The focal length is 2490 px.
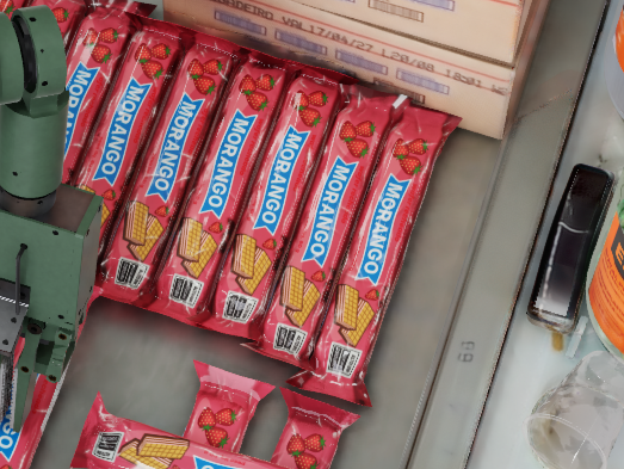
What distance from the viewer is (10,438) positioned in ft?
5.865

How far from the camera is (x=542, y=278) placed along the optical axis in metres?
1.882

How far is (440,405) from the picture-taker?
181.5 centimetres

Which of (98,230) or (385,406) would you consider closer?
(98,230)

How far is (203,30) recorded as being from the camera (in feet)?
6.342

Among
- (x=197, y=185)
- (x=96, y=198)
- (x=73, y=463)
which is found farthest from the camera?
(x=197, y=185)

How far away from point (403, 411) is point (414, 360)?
4.1 centimetres

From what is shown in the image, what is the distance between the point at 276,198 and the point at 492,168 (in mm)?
175

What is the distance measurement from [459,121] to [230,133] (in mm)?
178

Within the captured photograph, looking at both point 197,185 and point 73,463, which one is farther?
point 197,185

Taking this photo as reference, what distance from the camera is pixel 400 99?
6.285 feet

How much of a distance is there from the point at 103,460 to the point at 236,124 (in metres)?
0.293

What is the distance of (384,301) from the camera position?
1.846m

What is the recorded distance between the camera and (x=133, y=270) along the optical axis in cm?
184.8

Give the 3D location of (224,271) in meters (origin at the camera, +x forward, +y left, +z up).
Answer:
(1.849, 0.065, -0.028)

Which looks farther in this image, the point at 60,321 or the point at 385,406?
the point at 385,406

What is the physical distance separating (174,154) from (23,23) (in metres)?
0.398

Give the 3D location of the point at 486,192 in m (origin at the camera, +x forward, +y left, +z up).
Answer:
(1.905, -0.134, 0.032)

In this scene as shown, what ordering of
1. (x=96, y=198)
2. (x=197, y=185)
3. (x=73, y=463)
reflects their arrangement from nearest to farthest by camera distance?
(x=96, y=198) → (x=73, y=463) → (x=197, y=185)

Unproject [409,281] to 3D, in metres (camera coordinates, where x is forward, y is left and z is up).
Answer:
(1.880, -0.074, -0.035)

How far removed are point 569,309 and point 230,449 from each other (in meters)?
0.283

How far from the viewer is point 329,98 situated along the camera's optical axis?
191.3cm

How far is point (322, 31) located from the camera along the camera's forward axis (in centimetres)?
187.0
